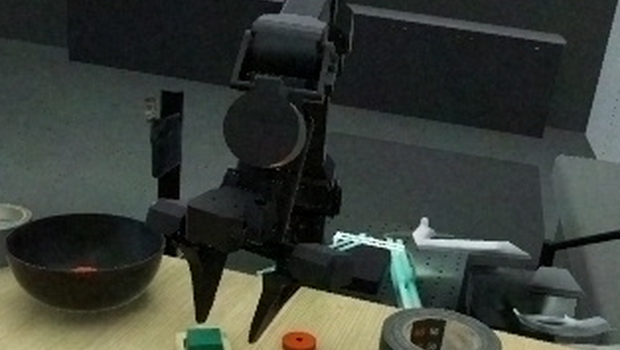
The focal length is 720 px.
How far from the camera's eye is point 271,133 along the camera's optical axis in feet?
1.79

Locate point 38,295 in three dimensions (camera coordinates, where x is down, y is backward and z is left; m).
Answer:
(0.129, -0.780, 0.285)

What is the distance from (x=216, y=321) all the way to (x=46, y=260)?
22.6cm

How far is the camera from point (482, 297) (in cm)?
103.1

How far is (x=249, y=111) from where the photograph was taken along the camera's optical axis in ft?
1.80

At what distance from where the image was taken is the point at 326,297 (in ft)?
2.94

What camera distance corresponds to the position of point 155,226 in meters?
0.65

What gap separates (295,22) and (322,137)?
34.9 centimetres

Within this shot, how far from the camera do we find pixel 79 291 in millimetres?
767

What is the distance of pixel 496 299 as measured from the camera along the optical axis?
40.50 inches

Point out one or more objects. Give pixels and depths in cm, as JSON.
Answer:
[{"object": "black bowl", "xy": [103, 246], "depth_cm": 91.5}]

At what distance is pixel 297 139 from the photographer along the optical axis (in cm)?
54.4

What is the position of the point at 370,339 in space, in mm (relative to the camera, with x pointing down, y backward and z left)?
(187, -807, -70)
